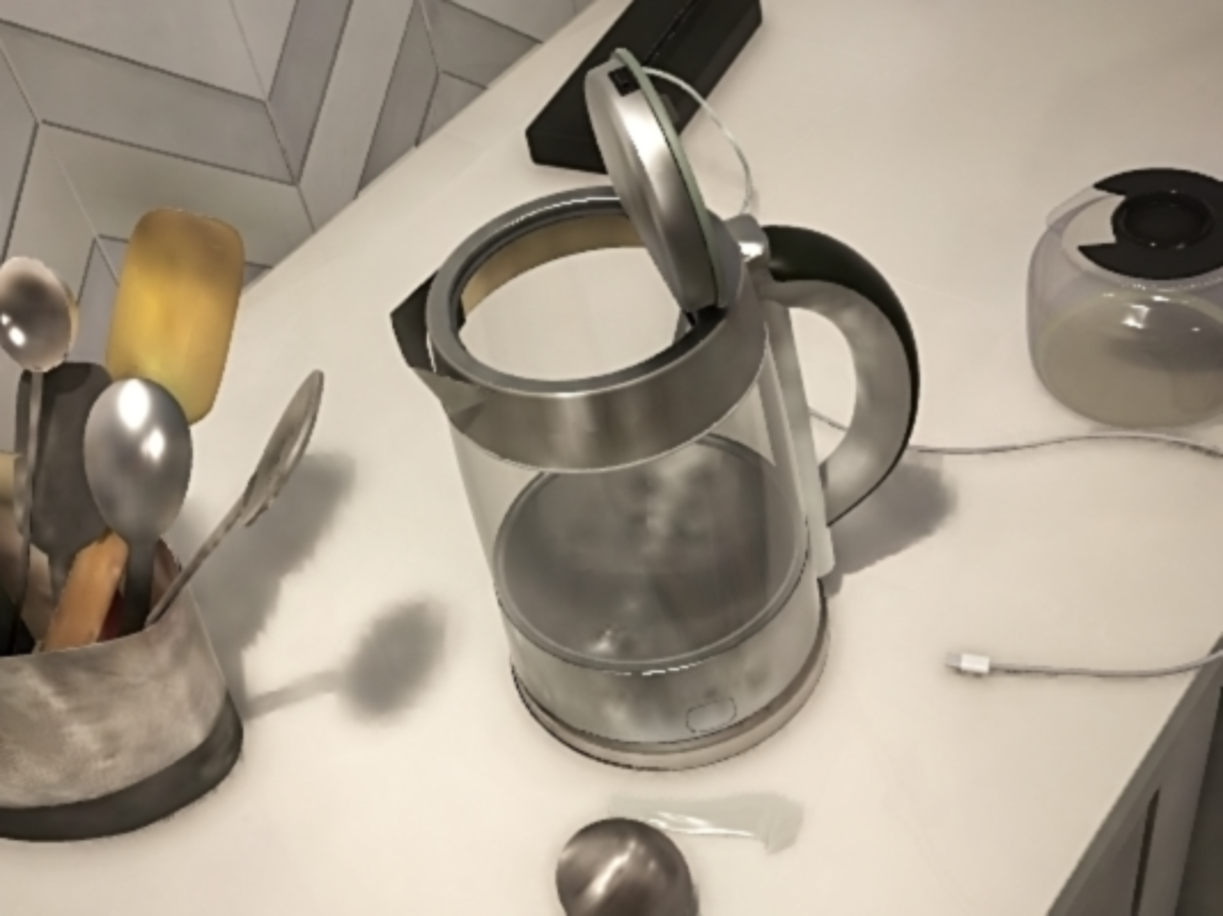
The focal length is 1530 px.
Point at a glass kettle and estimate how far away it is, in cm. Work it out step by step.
Position in the image: (666, 513)
Edges: (497, 596), (815, 232)
Apparent size = √((815 - 497)² + (596 - 232)²) = 483 px
Physical size ≈ 20.5 cm
Depth = focal length · physical size / apparent size = 1530 · 20.5 / 483 = 64.9 cm
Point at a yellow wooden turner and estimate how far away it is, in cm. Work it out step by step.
Position in the image: (161, 340)
Edges: (159, 383), (196, 213)
Apparent size = √((196 - 159)² + (383 - 213)²) = 174 px
Physical size ≈ 7.8 cm
Depth = focal length · physical size / apparent size = 1530 · 7.8 / 174 = 68.6 cm
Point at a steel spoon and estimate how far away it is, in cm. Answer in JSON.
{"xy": [134, 474], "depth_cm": 68.1}
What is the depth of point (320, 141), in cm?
104.2
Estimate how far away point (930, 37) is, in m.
1.078
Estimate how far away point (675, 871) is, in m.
0.661
